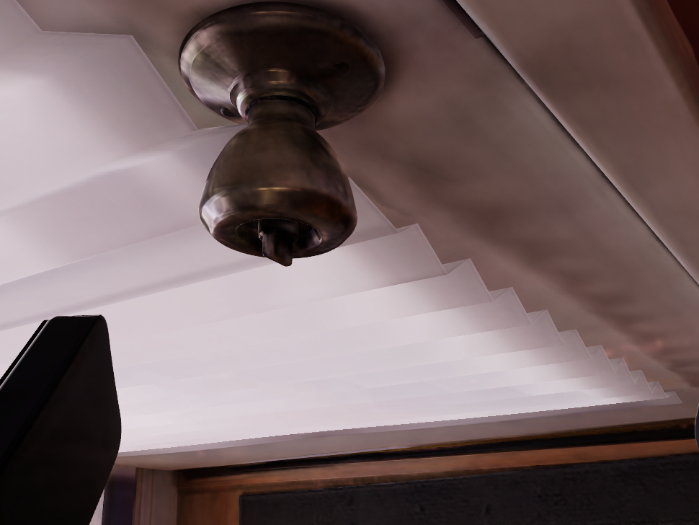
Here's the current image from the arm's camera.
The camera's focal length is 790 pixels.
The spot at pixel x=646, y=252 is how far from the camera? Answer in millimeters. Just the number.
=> 419
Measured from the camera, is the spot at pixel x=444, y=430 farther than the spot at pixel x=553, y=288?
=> Yes
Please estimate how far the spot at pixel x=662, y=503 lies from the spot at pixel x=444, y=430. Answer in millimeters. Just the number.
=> 279
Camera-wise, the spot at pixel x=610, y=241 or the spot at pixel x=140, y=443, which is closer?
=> spot at pixel x=610, y=241
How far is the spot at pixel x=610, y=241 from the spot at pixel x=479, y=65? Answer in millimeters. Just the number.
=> 182
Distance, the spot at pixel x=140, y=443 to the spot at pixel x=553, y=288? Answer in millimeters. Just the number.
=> 692
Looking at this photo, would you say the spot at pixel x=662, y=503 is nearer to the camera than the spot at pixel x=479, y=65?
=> No
